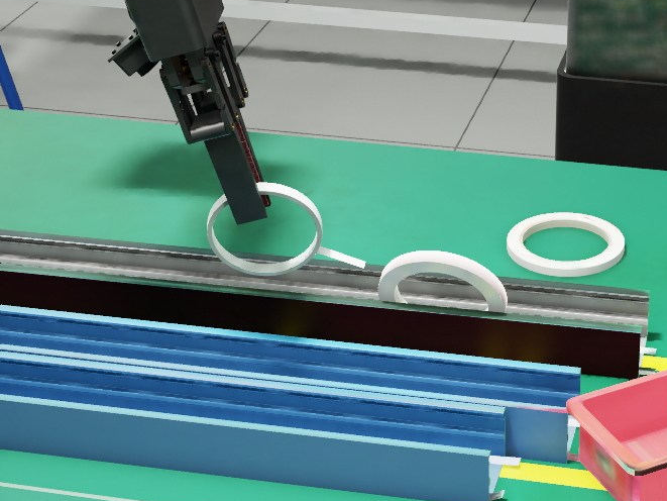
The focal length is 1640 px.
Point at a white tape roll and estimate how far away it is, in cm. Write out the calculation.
Location: (517, 246)
Endpoints: (506, 244), (624, 244)
Apparent size = 624 - 506 = 118 px
Actual size ≈ 10.4 cm
Depth = focal length · actual size / apparent size = 1640 · 10.4 / 118 = 144.5 cm
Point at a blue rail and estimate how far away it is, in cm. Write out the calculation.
Location: (419, 443)
Endpoints: (252, 479), (263, 380)
Apparent size = √((263 - 252)² + (479 - 380)²) = 100 px
Actual size ≈ 7.4 cm
Depth = focal length · actual size / apparent size = 1640 · 7.4 / 100 = 121.4 cm
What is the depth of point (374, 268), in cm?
133.8
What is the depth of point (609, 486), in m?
1.15
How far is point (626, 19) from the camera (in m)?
1.69
